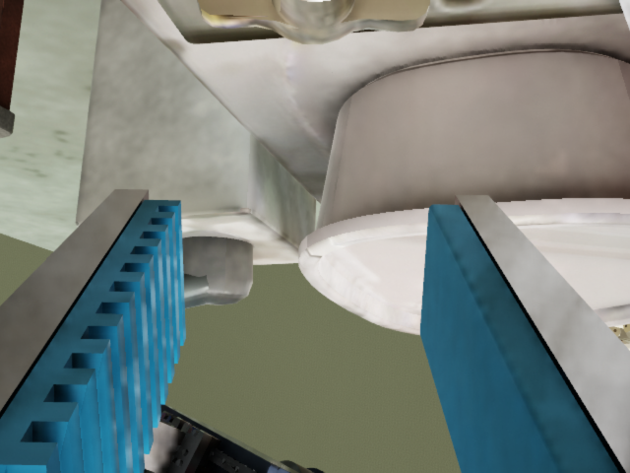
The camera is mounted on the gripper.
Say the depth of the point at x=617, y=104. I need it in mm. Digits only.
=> 231
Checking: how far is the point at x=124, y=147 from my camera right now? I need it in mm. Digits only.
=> 334
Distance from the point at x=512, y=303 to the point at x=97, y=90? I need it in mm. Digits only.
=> 315
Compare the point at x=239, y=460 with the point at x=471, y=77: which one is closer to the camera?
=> point at x=471, y=77
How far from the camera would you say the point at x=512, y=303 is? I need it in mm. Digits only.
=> 61
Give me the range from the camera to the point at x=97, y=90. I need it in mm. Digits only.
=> 348
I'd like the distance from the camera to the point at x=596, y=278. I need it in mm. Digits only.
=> 323
